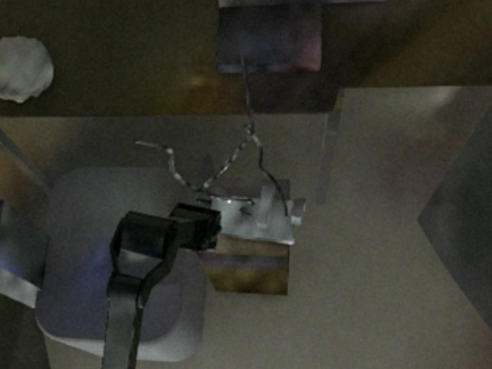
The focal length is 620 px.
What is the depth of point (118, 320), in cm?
80.1
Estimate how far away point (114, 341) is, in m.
0.810
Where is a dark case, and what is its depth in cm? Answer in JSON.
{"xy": [253, 27], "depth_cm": 134.8}
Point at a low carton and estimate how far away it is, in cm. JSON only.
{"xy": [253, 262], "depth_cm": 153.0}
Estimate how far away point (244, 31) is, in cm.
134.9
